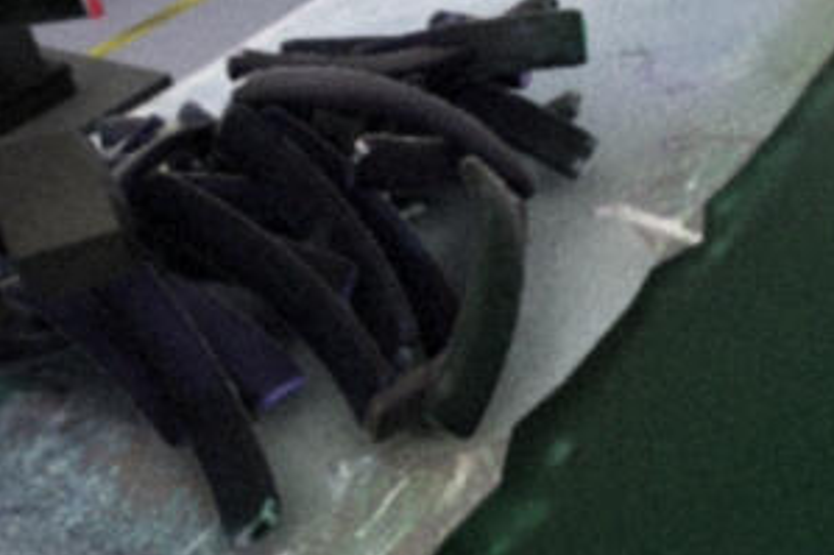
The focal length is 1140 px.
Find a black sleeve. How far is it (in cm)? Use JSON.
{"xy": [366, 90], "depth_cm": 49.2}
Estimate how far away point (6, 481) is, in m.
0.444
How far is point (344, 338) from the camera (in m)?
0.440
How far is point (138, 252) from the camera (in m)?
0.378
